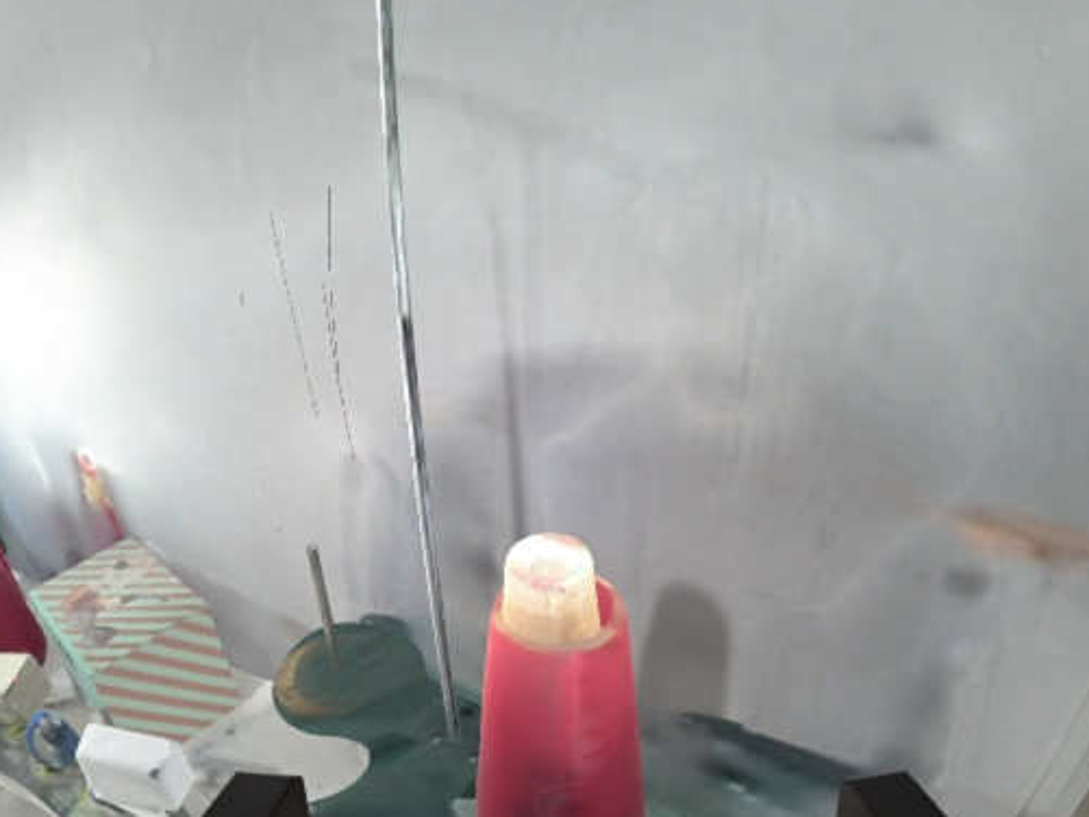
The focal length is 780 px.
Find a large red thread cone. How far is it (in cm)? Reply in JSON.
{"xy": [579, 807], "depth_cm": 28.6}
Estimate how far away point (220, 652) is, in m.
0.522
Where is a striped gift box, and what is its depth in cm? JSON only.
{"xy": [127, 624], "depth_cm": 47.5}
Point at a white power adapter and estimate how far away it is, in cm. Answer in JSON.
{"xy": [124, 772], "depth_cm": 37.6}
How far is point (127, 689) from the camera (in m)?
0.461
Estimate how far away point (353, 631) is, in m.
0.480
